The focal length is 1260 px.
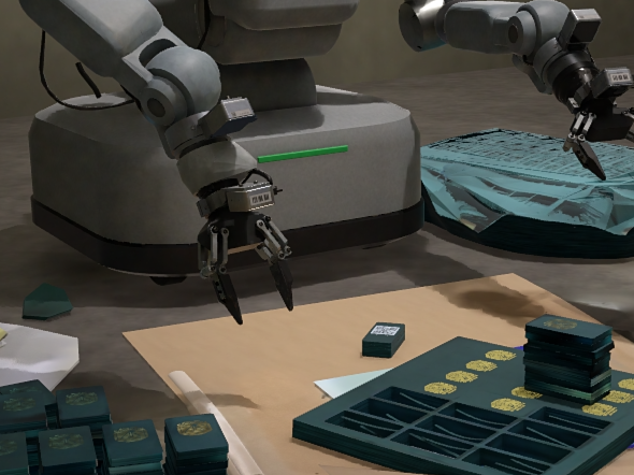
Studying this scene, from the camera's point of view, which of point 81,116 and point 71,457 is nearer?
point 71,457

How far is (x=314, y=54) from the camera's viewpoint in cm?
200.8

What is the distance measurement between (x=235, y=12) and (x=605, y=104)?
0.555 m

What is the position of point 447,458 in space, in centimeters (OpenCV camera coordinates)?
(13.5, 22.8, 130.8)

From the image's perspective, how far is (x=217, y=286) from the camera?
1.462m

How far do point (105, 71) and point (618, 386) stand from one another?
71.6 centimetres

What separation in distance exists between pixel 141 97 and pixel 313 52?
1.781ft

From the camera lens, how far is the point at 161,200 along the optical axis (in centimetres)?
188.5

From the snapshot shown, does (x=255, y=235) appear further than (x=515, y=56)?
No

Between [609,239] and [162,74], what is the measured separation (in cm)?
92.0

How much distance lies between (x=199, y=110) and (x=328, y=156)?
19.74 inches

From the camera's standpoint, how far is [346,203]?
2.016 meters

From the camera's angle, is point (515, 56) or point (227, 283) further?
point (515, 56)

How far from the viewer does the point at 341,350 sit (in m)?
1.709

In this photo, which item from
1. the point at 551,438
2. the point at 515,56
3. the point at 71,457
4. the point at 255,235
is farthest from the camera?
the point at 515,56

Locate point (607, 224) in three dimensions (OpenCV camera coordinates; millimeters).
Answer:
(479, -22, 2081)

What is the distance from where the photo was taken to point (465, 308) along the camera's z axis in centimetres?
187.5

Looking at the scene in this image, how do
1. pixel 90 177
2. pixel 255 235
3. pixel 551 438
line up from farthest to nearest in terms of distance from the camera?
pixel 90 177 > pixel 255 235 > pixel 551 438

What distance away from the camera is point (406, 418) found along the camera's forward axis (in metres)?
1.448

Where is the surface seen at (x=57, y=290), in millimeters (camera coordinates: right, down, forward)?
(-410, 84, 1996)

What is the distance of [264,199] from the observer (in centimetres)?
144.2

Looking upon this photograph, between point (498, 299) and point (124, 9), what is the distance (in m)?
0.746

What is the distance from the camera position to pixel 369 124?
6.645 feet
